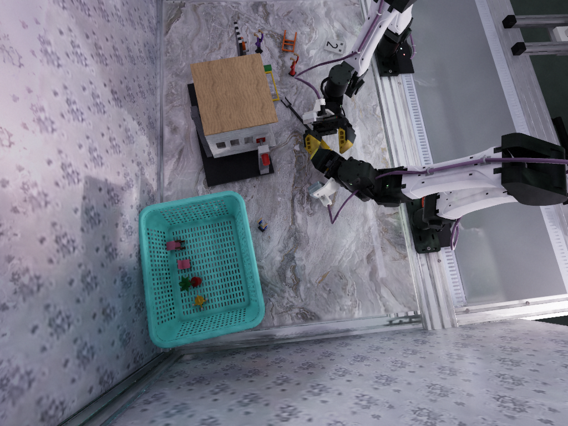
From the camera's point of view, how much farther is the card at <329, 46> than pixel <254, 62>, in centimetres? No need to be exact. Depth difference is 27 cm.
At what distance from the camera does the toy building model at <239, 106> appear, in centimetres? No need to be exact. 67 cm from the camera.
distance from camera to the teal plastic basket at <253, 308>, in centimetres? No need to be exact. Close to 72 cm.
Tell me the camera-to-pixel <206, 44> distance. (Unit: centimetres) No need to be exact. 95 cm or so.
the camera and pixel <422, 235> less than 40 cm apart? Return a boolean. false
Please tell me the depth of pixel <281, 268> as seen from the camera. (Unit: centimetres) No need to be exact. It's 80 cm away.
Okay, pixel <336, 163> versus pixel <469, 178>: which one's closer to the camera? It's pixel <469, 178>.
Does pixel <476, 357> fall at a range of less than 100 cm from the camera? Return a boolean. true
